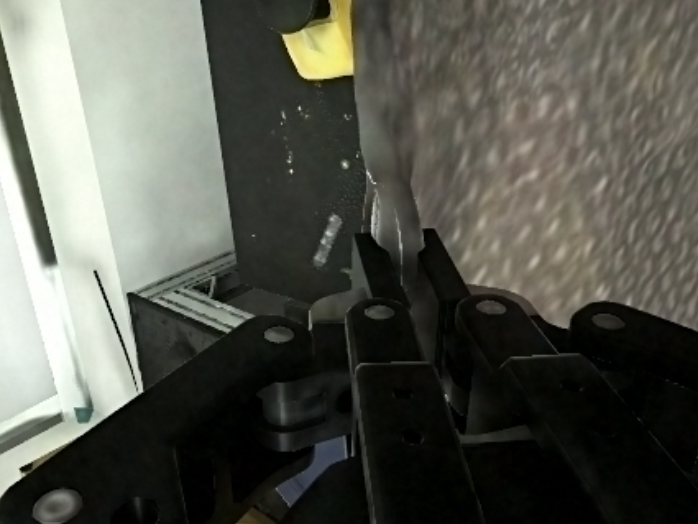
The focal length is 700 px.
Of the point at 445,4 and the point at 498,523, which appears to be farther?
the point at 445,4

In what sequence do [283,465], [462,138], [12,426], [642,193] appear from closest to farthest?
[283,465] → [462,138] → [642,193] → [12,426]

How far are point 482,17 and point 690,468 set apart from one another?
11.4cm

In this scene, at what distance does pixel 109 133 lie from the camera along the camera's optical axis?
991 mm

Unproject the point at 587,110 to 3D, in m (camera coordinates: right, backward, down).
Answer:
(0.070, -0.220, -0.045)

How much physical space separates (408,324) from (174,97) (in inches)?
40.37

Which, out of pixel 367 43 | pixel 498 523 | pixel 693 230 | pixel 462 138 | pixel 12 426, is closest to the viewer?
pixel 498 523

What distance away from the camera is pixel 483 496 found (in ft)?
0.295

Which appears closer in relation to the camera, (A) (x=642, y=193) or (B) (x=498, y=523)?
(B) (x=498, y=523)

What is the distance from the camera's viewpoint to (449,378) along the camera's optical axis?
13.7cm

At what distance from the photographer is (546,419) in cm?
9.4

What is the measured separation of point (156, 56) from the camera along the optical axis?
40.68 inches

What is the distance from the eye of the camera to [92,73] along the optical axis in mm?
954

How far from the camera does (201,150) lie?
1130mm

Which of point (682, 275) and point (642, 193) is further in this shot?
point (682, 275)

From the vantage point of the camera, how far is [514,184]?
0.217 meters

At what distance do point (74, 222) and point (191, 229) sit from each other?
0.187m

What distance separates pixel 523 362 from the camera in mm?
105

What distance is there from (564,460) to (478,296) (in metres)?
0.046

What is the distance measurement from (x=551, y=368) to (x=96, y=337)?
3.830ft

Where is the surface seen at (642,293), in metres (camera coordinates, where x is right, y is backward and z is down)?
(0.112, -0.286, 0.012)

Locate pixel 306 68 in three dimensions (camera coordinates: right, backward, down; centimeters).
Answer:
(-3.9, -62.0, -17.1)

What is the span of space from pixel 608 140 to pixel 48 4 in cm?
90.1
